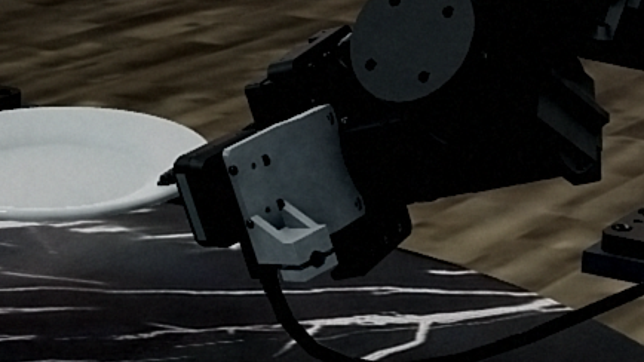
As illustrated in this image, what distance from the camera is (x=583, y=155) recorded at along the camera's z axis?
108.4 cm

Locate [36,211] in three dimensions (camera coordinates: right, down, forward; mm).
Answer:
(-128, 14, 1131)

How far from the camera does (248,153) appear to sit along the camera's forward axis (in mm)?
1059

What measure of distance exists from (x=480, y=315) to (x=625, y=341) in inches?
2.99

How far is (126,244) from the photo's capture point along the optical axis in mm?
1371

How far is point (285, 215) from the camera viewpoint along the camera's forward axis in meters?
1.067

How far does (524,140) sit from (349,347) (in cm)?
19.9

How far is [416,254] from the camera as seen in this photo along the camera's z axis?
1381 mm

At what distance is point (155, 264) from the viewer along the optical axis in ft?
4.387

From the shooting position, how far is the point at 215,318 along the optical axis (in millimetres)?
1257

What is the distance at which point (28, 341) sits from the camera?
1.208 metres

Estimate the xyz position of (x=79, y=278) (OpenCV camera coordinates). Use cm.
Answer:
(-12.5, 5.0, 130.8)

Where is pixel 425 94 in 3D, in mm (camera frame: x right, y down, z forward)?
(41, -34, 1004)

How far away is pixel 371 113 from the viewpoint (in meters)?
1.100
